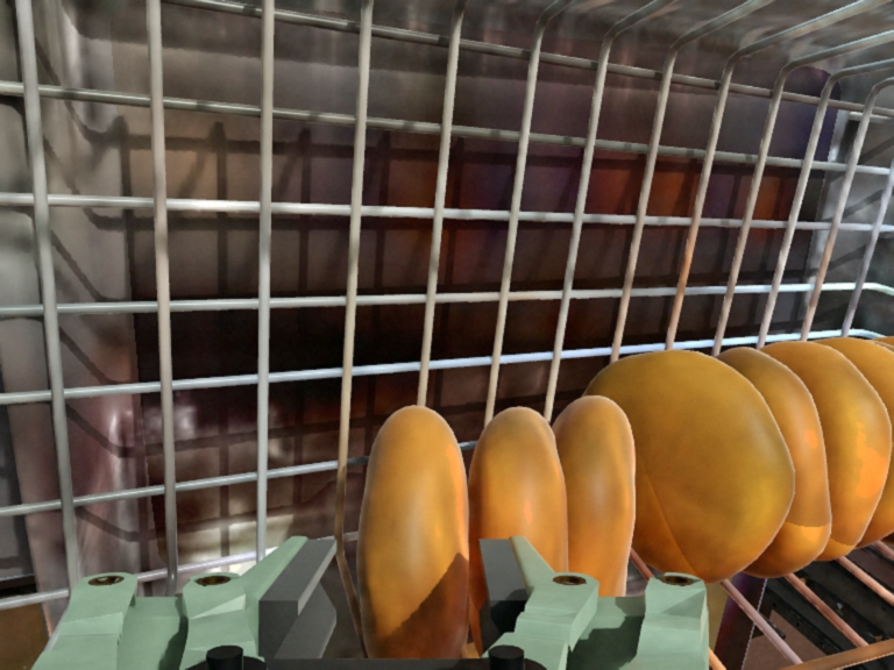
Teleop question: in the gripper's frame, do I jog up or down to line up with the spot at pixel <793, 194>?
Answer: up
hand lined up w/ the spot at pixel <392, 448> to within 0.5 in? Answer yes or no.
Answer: no
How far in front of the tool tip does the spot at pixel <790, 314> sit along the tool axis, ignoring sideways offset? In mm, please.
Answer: about 188 mm
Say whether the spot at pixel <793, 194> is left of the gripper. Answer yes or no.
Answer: no
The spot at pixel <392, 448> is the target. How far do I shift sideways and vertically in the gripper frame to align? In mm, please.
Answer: 5 mm left, 32 mm up
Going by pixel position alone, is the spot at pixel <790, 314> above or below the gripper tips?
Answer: above
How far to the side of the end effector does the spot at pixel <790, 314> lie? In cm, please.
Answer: 18.8 cm right
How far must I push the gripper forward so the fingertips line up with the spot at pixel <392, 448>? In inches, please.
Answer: about 0.7 in
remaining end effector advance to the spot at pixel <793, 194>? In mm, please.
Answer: about 158 mm
